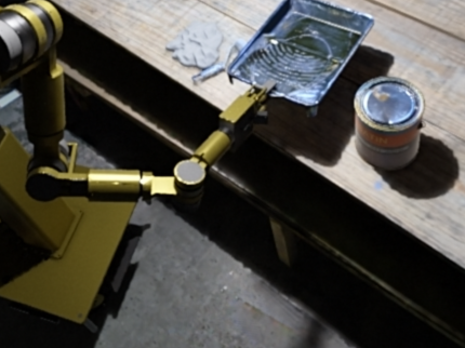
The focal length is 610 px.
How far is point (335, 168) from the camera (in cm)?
150.3
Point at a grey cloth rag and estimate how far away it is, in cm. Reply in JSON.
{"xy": [201, 48], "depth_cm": 179.4}
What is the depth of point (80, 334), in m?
2.10
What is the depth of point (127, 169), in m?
2.49
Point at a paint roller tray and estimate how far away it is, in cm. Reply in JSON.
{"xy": [306, 51], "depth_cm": 156.9}
